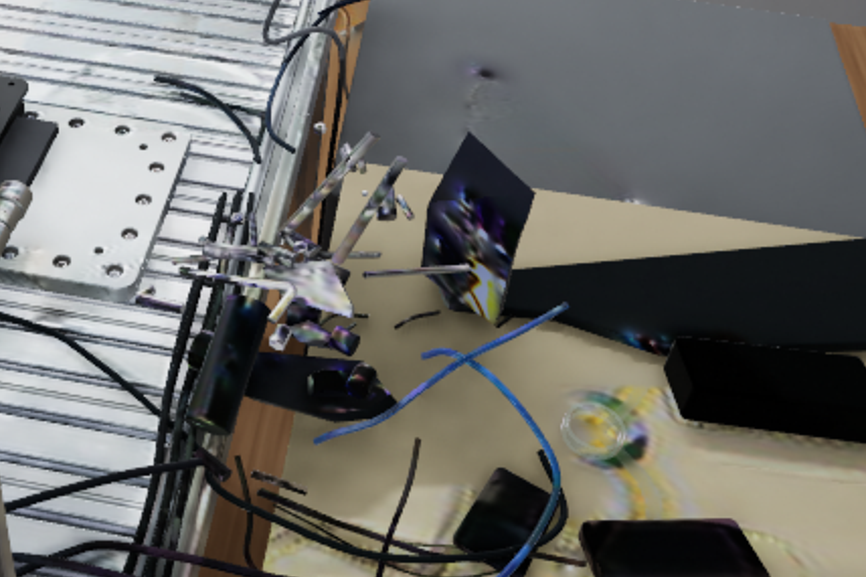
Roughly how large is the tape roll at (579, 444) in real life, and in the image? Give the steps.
Physical size ≈ 4.7 cm
Edge pixels: (564, 416), (621, 445)
Apparent size = √((621 - 564)² + (445 - 416)²) = 64 px
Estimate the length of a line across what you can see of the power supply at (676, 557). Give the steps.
Physical size ≈ 11.9 cm
Edge pixels: (587, 557), (758, 557)
Apparent size = 758 - 587 = 171 px
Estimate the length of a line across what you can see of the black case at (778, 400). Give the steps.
Physical size ≈ 6.6 cm
Edge pixels: (775, 430), (786, 348)
Apparent size = √((786 - 775)² + (430 - 348)²) = 83 px
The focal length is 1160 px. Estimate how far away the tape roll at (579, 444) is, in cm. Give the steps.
Distance = focal length × physical size / apparent size = 1160 × 4.7 / 64 = 85.2 cm
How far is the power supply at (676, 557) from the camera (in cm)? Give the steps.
Distance = focal length × physical size / apparent size = 1160 × 11.9 / 171 = 80.7 cm
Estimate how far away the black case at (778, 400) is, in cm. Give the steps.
Distance = focal length × physical size / apparent size = 1160 × 6.6 / 83 = 92.2 cm
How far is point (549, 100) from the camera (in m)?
1.392
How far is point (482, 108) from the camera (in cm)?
137.3
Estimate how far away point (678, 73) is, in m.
1.449
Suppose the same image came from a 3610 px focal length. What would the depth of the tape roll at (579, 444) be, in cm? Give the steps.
Distance = focal length × physical size / apparent size = 3610 × 4.7 / 64 = 265.1 cm
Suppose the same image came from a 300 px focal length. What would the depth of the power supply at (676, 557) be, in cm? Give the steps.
Distance = focal length × physical size / apparent size = 300 × 11.9 / 171 = 20.9 cm
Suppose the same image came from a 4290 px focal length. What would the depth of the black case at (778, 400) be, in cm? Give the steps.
Distance = focal length × physical size / apparent size = 4290 × 6.6 / 83 = 341.1 cm
